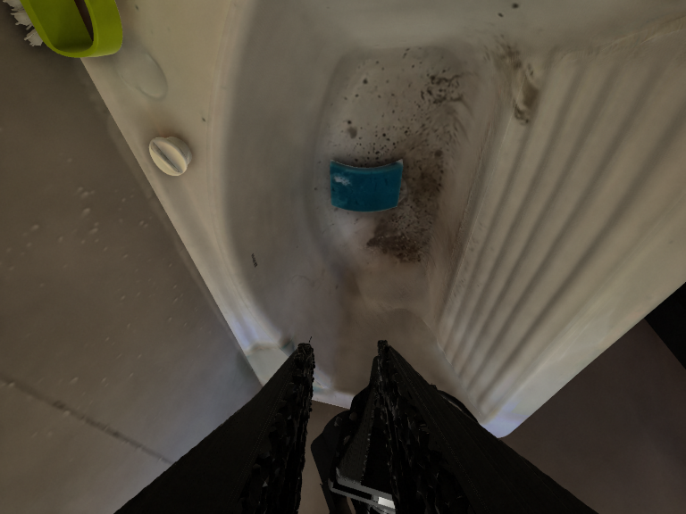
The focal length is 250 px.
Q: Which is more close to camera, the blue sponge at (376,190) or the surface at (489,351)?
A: The surface at (489,351).
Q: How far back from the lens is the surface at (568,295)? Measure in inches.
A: 7.7 in.
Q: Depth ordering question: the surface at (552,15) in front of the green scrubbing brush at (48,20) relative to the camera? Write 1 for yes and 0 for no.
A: 0
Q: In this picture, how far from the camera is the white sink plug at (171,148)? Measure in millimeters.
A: 175 mm.
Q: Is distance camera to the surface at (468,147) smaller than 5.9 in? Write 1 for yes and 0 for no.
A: 0
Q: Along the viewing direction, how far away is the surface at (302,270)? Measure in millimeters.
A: 410 mm.
